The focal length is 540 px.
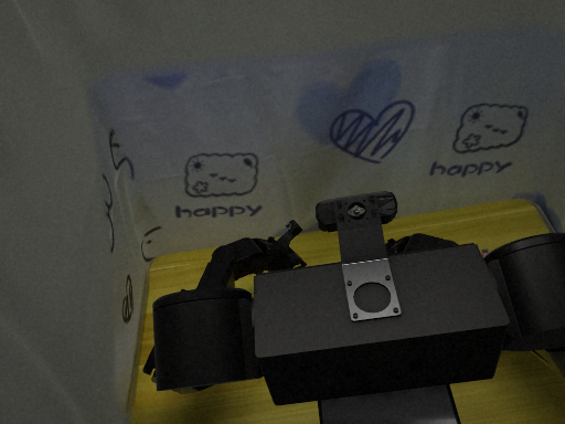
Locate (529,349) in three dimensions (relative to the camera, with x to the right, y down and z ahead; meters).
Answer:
(0.293, 0.163, 0.640)

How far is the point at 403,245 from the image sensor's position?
1130 millimetres

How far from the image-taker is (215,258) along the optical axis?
113.0cm

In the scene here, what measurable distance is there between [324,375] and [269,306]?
97 millimetres

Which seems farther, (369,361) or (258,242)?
(258,242)

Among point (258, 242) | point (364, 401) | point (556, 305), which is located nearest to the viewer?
point (556, 305)

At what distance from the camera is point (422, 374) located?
60.3 centimetres

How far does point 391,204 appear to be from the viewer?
618 mm

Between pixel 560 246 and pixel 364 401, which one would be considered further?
pixel 364 401

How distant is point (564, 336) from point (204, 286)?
2.189 feet

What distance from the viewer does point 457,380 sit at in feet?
2.029

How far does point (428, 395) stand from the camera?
0.618 metres

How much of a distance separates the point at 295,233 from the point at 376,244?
61.3 centimetres

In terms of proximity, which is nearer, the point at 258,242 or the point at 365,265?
the point at 365,265

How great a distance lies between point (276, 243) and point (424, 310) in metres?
0.708

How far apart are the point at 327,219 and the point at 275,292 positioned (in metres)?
0.102

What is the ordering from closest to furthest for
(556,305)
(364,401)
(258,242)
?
(556,305) < (364,401) < (258,242)

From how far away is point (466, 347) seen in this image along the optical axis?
0.565 m

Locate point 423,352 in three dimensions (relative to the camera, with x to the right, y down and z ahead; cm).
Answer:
(14.8, 14.8, 56.8)

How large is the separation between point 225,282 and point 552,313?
0.666 m

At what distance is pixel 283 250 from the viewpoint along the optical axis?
123.3 centimetres

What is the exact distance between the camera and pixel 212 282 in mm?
1079

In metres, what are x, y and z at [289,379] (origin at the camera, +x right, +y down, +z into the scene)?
(0.008, 0.184, 0.591)
